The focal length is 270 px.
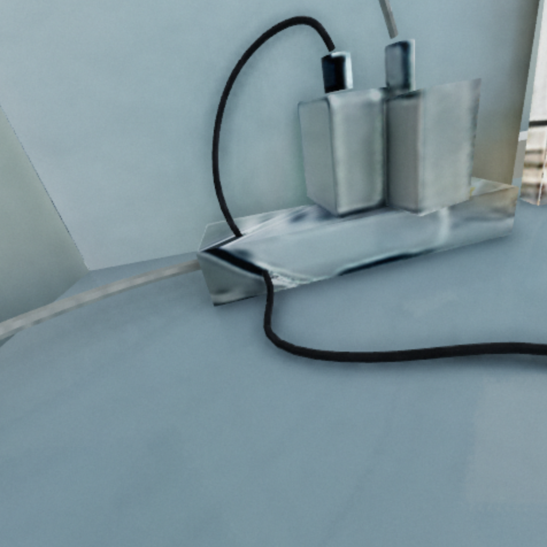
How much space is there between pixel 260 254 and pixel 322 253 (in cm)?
3.0

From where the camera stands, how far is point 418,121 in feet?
0.295

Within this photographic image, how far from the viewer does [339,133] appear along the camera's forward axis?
0.343ft

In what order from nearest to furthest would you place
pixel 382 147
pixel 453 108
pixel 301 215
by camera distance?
pixel 453 108 < pixel 382 147 < pixel 301 215

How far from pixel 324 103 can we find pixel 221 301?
102mm

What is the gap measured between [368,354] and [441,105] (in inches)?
3.74

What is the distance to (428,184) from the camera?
4.06 inches

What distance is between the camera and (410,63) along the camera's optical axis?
0.301 ft

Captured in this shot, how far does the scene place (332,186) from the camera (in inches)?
4.71

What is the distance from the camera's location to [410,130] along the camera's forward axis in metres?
0.095

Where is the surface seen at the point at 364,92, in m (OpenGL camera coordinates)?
(0.040, 0.076, -0.098)

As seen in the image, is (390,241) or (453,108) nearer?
(453,108)

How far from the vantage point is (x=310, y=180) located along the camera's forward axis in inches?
5.74

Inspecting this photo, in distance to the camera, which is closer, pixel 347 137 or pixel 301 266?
pixel 347 137

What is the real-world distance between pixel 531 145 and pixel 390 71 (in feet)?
0.395

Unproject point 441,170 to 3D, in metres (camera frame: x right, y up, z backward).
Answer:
(0.072, 0.044, -0.102)

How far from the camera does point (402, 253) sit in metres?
0.132
